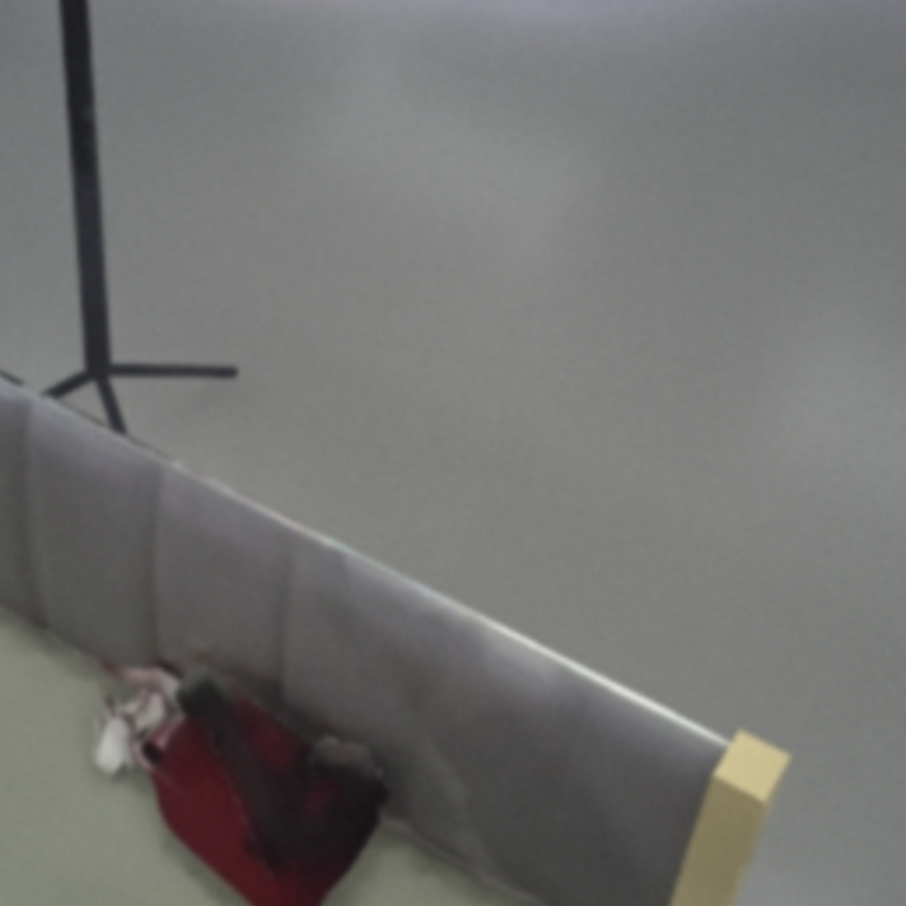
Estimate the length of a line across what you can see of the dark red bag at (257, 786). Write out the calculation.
True size ≈ 16.7 cm
Edge pixels: (206, 867), (294, 731)
Apparent size = √((294 − 206)² + (867 − 731)²) = 162 px
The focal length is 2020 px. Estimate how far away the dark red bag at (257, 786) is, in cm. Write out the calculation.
Distance = focal length × true size / apparent size = 2020 × 16.7 / 162 = 208.2 cm
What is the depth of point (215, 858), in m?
2.055
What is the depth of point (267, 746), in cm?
203.7
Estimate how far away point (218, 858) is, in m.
2.052
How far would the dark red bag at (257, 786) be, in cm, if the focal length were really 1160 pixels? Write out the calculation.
Distance = focal length × true size / apparent size = 1160 × 16.7 / 162 = 119.6 cm
